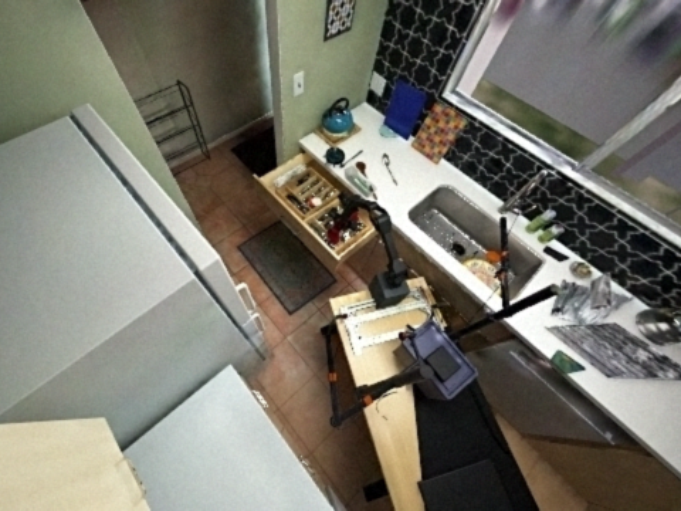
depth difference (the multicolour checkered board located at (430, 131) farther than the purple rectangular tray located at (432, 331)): 0.5m
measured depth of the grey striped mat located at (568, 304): 1.7m
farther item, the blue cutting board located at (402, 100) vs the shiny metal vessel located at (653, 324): the blue cutting board
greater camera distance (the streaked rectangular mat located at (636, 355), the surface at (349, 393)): the surface at (349, 393)
